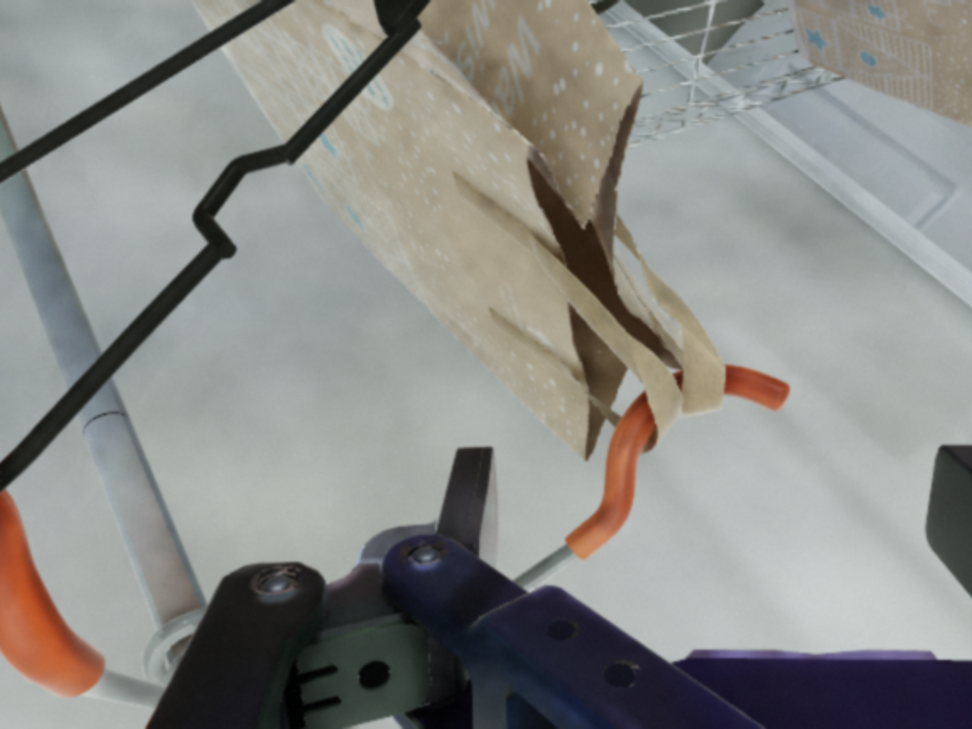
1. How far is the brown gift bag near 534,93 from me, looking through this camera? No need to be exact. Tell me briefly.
About 14 inches.
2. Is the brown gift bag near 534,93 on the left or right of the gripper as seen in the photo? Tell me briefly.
left
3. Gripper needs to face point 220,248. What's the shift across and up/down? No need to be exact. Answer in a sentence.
Translate 5 inches left and 1 inch up.
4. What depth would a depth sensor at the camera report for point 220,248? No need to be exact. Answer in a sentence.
The depth is 8 inches.
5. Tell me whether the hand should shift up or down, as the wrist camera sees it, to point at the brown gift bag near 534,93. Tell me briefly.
Up, in the image.
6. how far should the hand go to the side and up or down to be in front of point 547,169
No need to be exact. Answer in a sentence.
Slide 1 inch left and 2 inches up.
